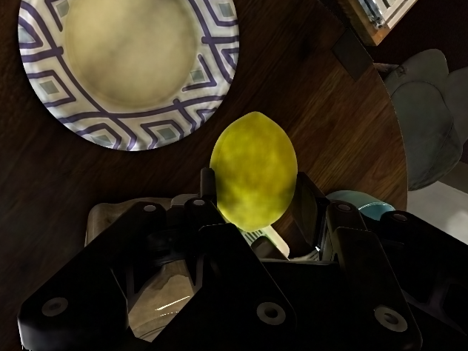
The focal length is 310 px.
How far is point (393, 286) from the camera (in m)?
0.07
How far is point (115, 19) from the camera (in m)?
0.23
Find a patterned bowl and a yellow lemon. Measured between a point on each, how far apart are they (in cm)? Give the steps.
Patterned bowl: at (118, 24), depth ≈ 23.7 cm
Yellow lemon: at (258, 151), depth ≈ 14.6 cm
Difference across the image ≈ 13.1 cm
Depth difference = 23.7 - 14.6 = 9.1 cm
Straight-line distance = √(difference across the image² + depth difference²) = √(13.1² + 9.1²) = 16.0 cm
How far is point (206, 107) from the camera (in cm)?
24.5
